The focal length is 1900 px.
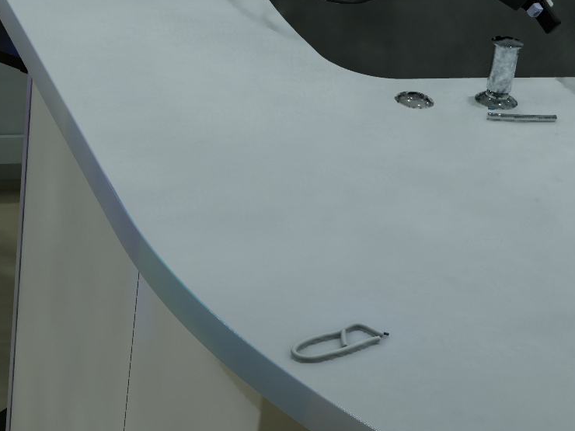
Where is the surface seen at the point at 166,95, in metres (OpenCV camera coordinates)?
(-0.137, -0.136, 2.160)

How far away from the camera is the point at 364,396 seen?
5.284 feet

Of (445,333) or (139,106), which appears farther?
(139,106)

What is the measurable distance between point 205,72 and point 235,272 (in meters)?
0.504

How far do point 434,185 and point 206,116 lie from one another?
0.276m

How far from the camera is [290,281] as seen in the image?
178.5 cm

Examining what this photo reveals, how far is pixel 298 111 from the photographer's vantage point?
2.165 metres

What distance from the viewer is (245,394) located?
71.57 inches

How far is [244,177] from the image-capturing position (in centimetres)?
198.4

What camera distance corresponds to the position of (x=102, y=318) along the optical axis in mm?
2334

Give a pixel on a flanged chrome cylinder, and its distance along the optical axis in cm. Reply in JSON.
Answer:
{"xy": [503, 47], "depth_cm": 222.1}

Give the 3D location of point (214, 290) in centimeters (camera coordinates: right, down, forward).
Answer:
(-6.8, 6.9, 175.1)

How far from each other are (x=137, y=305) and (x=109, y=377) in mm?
168

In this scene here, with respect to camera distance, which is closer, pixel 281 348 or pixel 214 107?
pixel 281 348

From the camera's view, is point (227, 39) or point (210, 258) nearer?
point (210, 258)

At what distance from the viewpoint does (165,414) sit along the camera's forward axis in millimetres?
2085

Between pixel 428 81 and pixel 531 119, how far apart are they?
0.147 meters

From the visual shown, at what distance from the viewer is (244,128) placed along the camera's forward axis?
2.101 m
